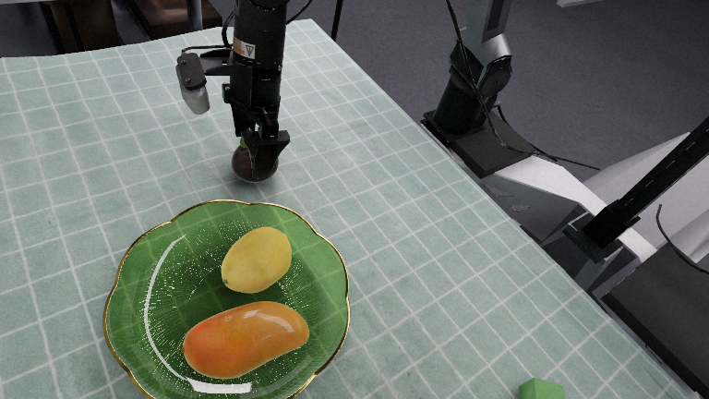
Quick one: depth of the orange yellow mango at (219, 334) (inches)? Round it.
Answer: About 15 in.
Depth to the yellow lemon at (245, 261), please. Measure in inches. Round it.
Answer: About 17 in.
In this picture, how far from the camera is the point at (660, 227) (inches)? Round it.
Answer: About 28 in.
Distance, the point at (486, 63) to the orange yellow mango at (219, 334) (inches)? Round it.
Answer: About 20 in.
